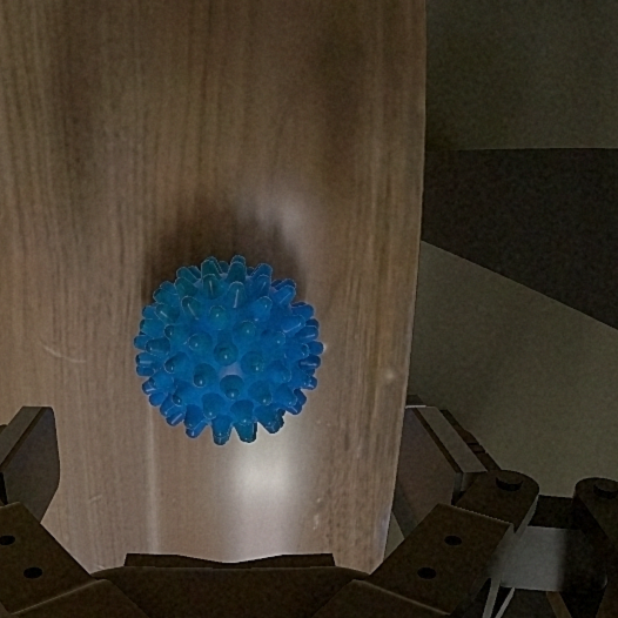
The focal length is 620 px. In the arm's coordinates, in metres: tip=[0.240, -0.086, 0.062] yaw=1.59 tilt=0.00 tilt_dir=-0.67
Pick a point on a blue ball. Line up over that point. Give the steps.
Blue ball: at (193, 356)
Where the gripper would land: (229, 377)
Error right in the image ≈ -0.011 m
Error up in the image ≈ 0.005 m
Image right, in the arm's axes = (cos(yaw), sin(yaw)) = (cos(1.59), sin(1.59)) = (-0.019, 1.000)
Image up, in the arm's axes = (-sin(yaw), cos(yaw)) = (-1.000, -0.019)
Move = error right × image right + error up × image up = -0.011 × (-0.019, 1.000) + 0.005 × (-1.000, -0.019) = (-0.005, -0.011) m
Goal = tip + move = (0.240, -0.086) + (-0.005, -0.011) = (0.235, -0.097) m
Distance to move = √((-0.005)² + (-0.011)²) = 0.012 m
Lined up before the move (within 0.02 m)? 0.012 < 0.02, so yes
